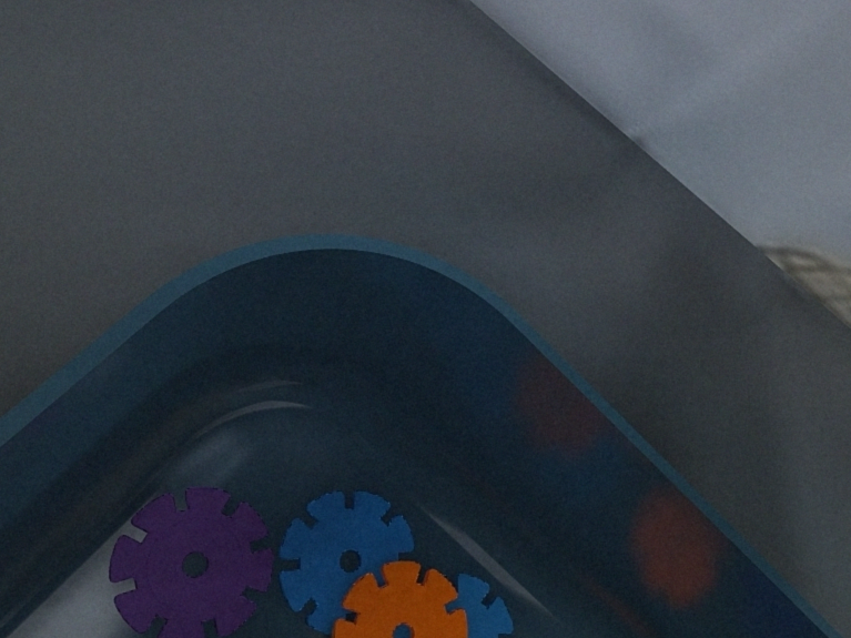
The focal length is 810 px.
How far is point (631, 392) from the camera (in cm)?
24.5
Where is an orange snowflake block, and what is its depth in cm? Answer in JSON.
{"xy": [382, 620], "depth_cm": 18.3}
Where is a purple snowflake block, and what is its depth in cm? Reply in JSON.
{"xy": [225, 539], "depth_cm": 17.4}
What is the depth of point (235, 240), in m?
0.200
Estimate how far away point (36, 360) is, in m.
0.171
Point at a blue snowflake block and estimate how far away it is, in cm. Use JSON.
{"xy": [382, 538], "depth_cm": 19.1}
